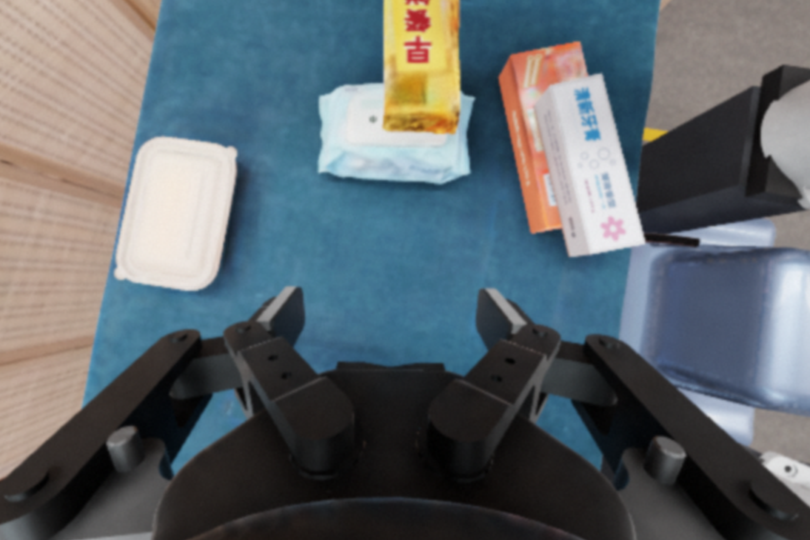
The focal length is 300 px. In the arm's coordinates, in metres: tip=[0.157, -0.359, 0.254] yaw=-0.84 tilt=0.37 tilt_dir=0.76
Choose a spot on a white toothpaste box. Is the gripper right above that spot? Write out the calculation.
White toothpaste box: pixel (590, 200)
Spot straight below the gripper: (391, 288)
Error right in the picture ≈ 0.216 m
Error up in the picture ≈ 0.100 m
Picture right, in the arm's axes = (cos(yaw), sin(yaw)) = (cos(-0.84), sin(-0.84)) = (0.667, -0.745)
Picture up, in the arm's axes = (-sin(yaw), cos(yaw)) = (0.745, 0.667)
Move = error right · picture right + error up · picture up = 0.216 · (0.667, -0.745) + 0.100 · (0.745, 0.667) = (0.219, -0.094) m
Goal = tip + move = (0.157, -0.359) + (0.219, -0.094) = (0.376, -0.453) m
Length of the move = √(0.219² + (-0.094)²) = 0.238 m
Lined up (within 0.02 m)? 0.238 ≥ 0.02, so no
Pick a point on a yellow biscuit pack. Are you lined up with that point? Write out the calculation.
Yellow biscuit pack: pixel (419, 53)
Spot straight below the gripper: (391, 288)
Error right in the picture ≈ 0.020 m
Error up in the picture ≈ 0.182 m
Picture right, in the arm's axes = (cos(yaw), sin(yaw)) = (cos(-0.84), sin(-0.84)) = (0.667, -0.745)
Picture up, in the arm's axes = (-sin(yaw), cos(yaw)) = (0.745, 0.667)
Move = error right · picture right + error up · picture up = 0.020 · (0.667, -0.745) + 0.182 · (0.745, 0.667) = (0.149, 0.106) m
Goal = tip + move = (0.157, -0.359) + (0.149, 0.106) = (0.306, -0.253) m
Length of the move = √(0.149² + 0.106²) = 0.183 m
Lined up (within 0.02 m)? 0.183 ≥ 0.02, so no
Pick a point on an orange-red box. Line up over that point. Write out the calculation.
Orange-red box: pixel (530, 162)
Spot straight below the gripper: (391, 288)
Error right in the picture ≈ 0.172 m
Error up in the picture ≈ 0.161 m
Picture right, in the arm's axes = (cos(yaw), sin(yaw)) = (cos(-0.84), sin(-0.84)) = (0.667, -0.745)
Picture up, in the arm's axes = (-sin(yaw), cos(yaw)) = (0.745, 0.667)
Move = error right · picture right + error up · picture up = 0.172 · (0.667, -0.745) + 0.161 · (0.745, 0.667) = (0.235, -0.021) m
Goal = tip + move = (0.157, -0.359) + (0.235, -0.021) = (0.392, -0.380) m
Length of the move = √(0.235² + (-0.021)²) = 0.236 m
Lined up before moving (within 0.02 m)? 0.236 ≥ 0.02, so no
